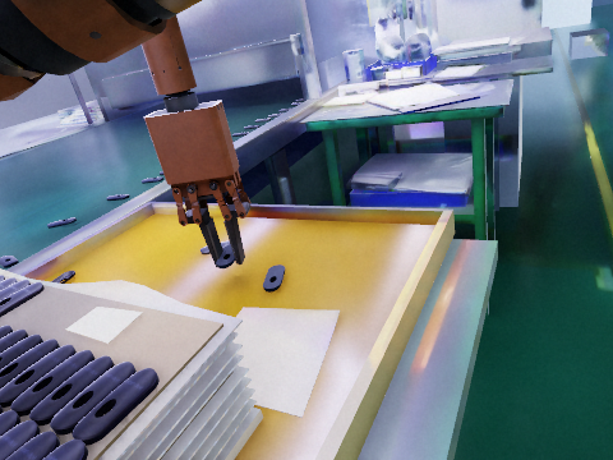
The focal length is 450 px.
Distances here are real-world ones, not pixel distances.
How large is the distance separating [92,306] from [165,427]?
0.161 meters

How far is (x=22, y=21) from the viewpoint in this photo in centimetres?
17.6

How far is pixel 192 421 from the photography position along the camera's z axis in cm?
32.9

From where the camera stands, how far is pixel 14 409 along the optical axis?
0.989 feet

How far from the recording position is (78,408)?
28.6 cm

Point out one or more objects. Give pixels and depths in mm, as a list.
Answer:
- cardboard sheet (169, 345): 332 mm

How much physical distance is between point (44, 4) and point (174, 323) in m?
0.243

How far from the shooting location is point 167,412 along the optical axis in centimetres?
29.5

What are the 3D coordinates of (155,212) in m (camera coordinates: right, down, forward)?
(-0.304, -0.035, 0.926)

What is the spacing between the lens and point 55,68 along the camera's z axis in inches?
7.86

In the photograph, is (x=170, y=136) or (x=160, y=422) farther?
(x=170, y=136)

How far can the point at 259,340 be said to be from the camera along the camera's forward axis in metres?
0.487

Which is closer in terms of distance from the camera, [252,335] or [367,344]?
[367,344]

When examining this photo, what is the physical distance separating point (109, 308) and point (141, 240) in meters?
0.435

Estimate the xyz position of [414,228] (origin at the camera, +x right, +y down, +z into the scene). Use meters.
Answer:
(0.159, -0.003, 0.648)

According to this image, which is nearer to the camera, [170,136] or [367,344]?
[367,344]

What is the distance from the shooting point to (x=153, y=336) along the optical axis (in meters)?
0.347

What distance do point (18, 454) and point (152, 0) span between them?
0.832 ft
